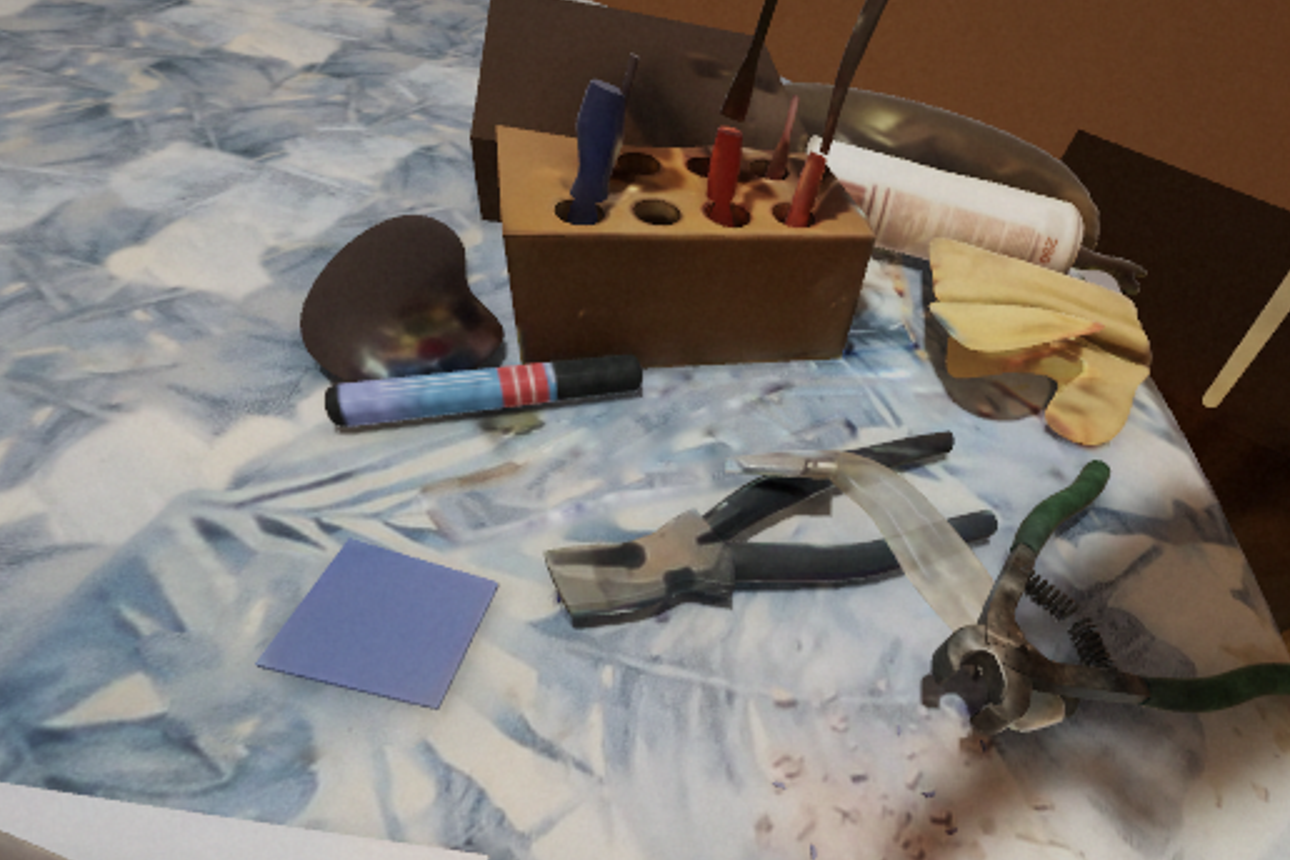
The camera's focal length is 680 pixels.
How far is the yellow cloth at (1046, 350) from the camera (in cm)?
40.9
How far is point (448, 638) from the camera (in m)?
0.247
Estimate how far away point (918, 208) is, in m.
0.430
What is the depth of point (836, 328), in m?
0.371
